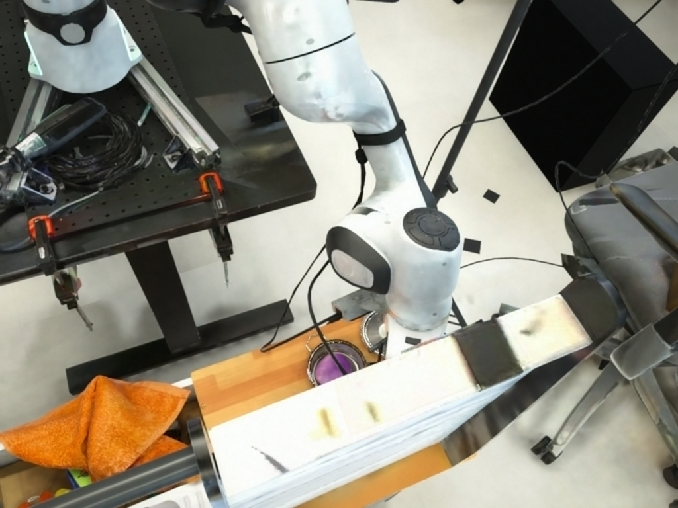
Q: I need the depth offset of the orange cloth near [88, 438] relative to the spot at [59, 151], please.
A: Around -0.123 m
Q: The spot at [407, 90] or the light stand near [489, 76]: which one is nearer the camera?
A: The light stand near [489, 76]
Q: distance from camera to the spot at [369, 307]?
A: Around 0.773 m
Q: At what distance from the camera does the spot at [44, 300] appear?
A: Around 1.532 m
